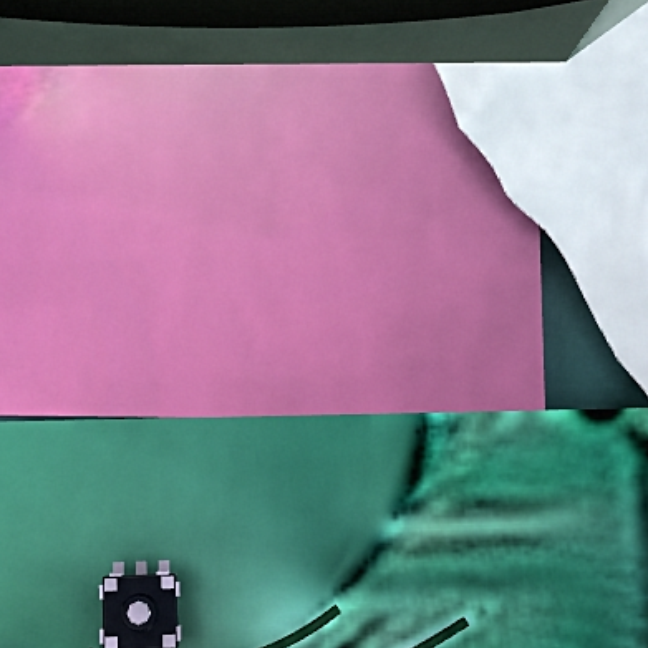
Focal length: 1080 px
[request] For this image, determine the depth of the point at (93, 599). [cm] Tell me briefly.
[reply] The point at (93, 599) lies at roughly 11.1 centimeters from the camera.
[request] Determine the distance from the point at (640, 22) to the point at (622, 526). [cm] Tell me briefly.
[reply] The distance separating the point at (640, 22) and the point at (622, 526) is roughly 5.6 centimeters.
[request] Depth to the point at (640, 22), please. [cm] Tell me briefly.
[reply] The distance between the lens and the point at (640, 22) is 12.4 centimeters.
